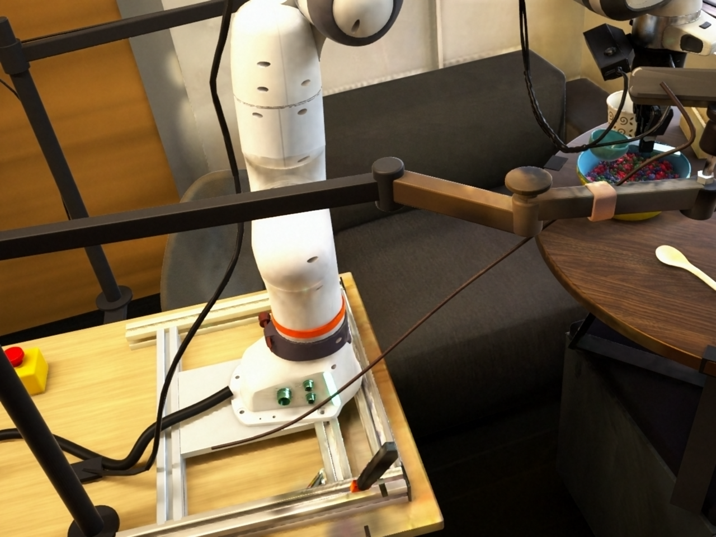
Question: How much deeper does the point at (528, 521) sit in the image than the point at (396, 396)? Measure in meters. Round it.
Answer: approx. 0.7 m

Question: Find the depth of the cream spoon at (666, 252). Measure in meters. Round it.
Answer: approx. 1.1 m

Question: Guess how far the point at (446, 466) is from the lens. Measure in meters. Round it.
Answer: approx. 2.1 m

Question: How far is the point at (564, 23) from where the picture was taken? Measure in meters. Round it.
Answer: approx. 2.7 m

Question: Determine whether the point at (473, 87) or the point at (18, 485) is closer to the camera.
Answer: the point at (18, 485)

